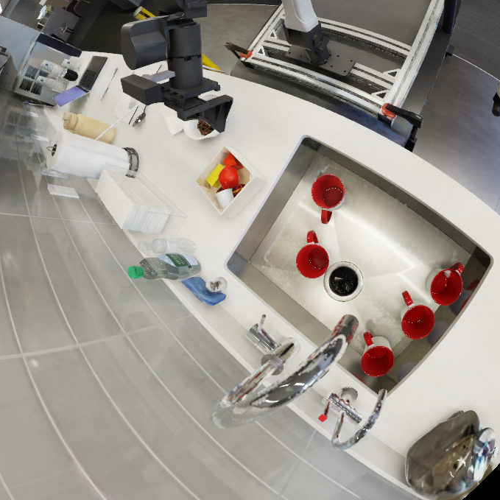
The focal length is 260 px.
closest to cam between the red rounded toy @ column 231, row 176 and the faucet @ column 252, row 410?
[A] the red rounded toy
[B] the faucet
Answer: [B] the faucet
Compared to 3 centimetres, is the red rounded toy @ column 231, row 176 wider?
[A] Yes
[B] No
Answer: [A] Yes
